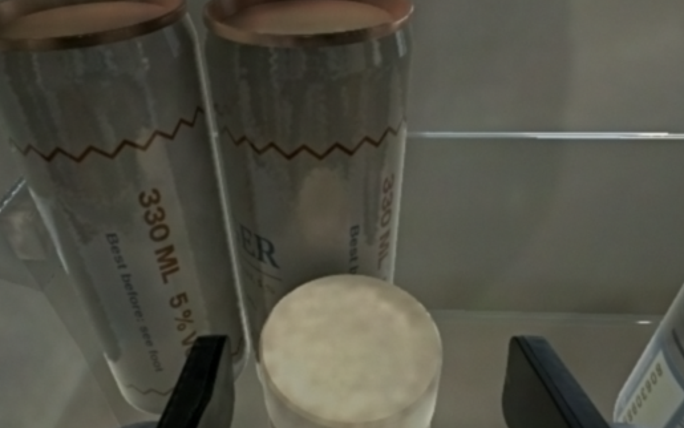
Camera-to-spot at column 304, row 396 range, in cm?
I'd say 10.5 centimetres.
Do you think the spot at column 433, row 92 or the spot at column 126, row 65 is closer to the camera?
The spot at column 126, row 65 is closer.
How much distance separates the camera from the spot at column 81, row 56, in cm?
10.3 centimetres.
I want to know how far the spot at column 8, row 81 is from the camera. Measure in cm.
The spot at column 8, row 81 sits about 10.4 centimetres away.
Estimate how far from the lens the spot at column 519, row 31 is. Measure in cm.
16.6 centimetres or so.
